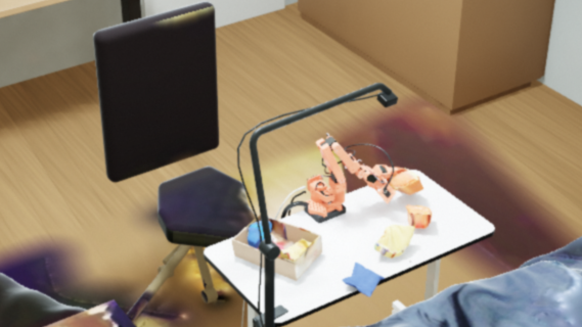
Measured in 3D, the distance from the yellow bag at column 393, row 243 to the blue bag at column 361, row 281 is 0.17 m.
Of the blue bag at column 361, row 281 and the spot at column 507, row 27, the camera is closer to the blue bag at column 361, row 281.
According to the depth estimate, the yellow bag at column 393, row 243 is 3.34 m from the camera.
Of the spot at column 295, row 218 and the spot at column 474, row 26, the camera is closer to the spot at column 295, row 218.
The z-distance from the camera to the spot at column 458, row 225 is 3.49 m.
